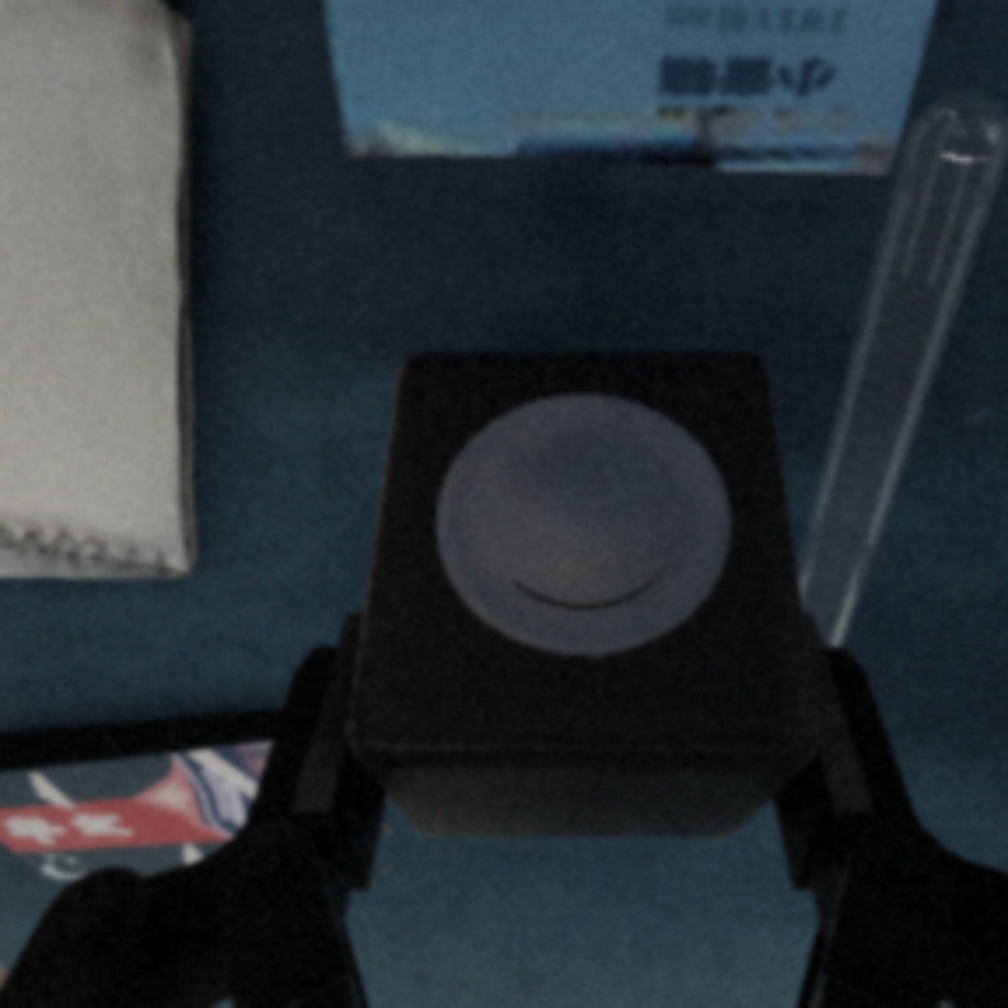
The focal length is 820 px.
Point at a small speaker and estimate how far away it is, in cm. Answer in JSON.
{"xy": [617, 610], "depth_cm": 11.0}
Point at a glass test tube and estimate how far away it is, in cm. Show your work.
Position in the image: (922, 302)
Opposite edges: (850, 353), (933, 381)
Size in the image = sqrt((933 - 850)^2 + (381 - 353)^2) = 88 px
True size ≈ 1.9 cm
Depth = focal length * true size / size in the image = 820 * 1.9 / 88 = 17.7 cm
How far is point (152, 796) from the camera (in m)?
0.312
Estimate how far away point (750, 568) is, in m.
0.113
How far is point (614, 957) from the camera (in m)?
0.460
